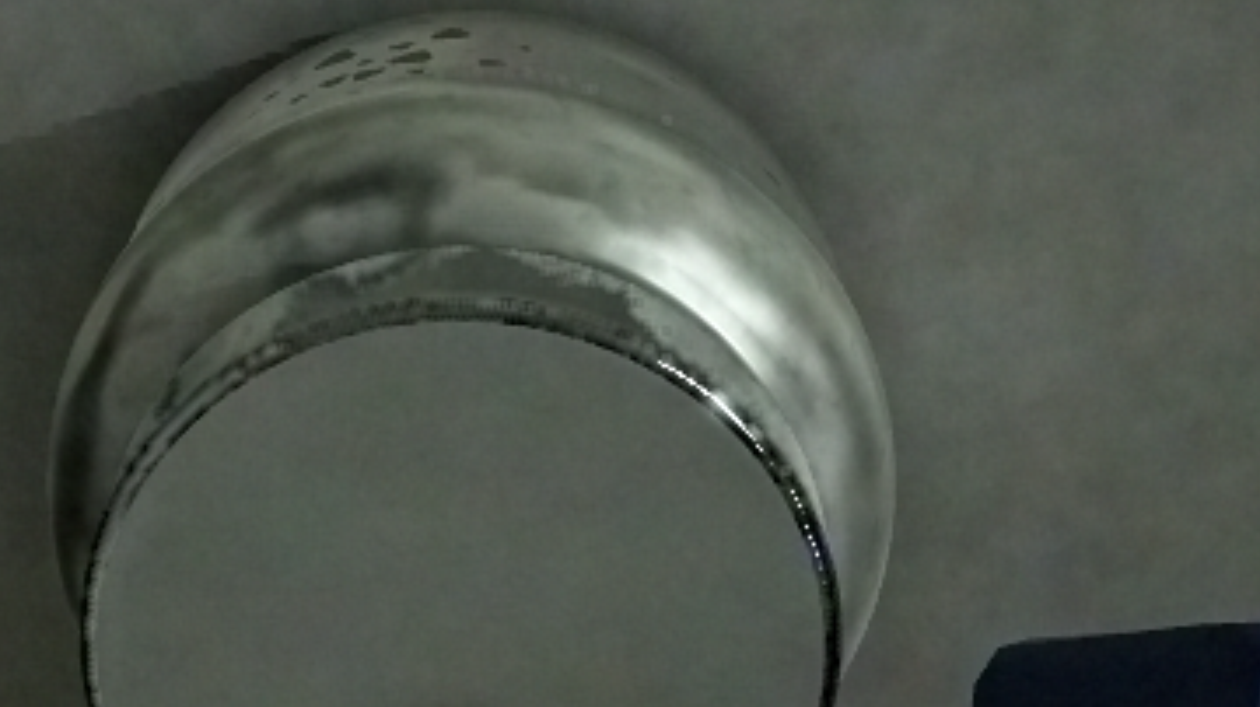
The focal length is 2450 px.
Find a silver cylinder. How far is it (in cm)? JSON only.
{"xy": [551, 645], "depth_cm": 20.3}
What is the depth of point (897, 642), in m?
0.274
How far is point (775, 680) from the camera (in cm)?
20.4
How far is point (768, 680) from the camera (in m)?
0.204
